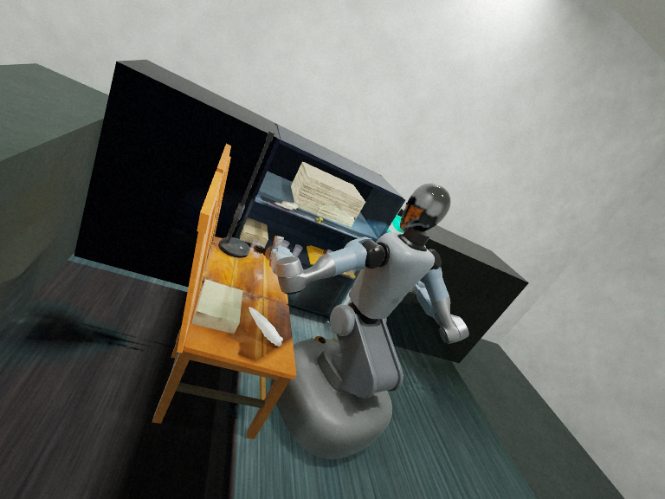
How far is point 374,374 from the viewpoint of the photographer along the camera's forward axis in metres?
1.426

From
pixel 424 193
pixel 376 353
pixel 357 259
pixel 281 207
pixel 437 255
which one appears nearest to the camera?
pixel 357 259

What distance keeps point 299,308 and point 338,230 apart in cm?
65.0

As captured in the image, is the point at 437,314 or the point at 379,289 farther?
the point at 437,314

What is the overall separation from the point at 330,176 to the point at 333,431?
1440mm

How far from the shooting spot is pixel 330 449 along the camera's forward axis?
1.449 meters

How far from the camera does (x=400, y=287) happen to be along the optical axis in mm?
1445

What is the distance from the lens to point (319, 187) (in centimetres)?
193.1

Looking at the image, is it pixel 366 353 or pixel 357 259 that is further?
pixel 366 353

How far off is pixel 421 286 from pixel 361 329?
502 mm

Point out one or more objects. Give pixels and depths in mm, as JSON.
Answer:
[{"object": "beige box", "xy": [216, 303], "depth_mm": 1332}, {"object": "black round stand", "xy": [229, 243], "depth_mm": 1841}]

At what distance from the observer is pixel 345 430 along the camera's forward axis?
1.439 metres

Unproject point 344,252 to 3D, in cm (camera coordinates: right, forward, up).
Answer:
(4.4, 128.2, -1.1)

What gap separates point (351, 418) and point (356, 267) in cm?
69.2

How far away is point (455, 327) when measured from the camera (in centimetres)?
155.7

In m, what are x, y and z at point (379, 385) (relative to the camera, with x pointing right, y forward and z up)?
(0.201, 1.449, -0.577)

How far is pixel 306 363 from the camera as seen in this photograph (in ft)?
5.366

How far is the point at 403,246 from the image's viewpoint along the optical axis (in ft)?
4.546
